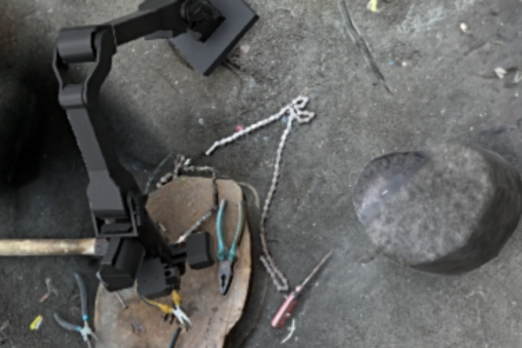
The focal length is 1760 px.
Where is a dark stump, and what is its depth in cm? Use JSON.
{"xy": [449, 231], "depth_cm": 273.9}
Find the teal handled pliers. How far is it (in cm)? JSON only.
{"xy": [231, 256], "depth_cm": 294.6}
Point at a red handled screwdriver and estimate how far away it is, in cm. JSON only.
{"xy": [290, 307], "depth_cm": 294.3}
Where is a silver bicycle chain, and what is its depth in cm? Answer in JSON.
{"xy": [271, 268], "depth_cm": 298.5}
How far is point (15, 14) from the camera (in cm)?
323.5
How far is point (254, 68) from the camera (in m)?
3.043
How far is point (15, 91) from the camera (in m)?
3.205
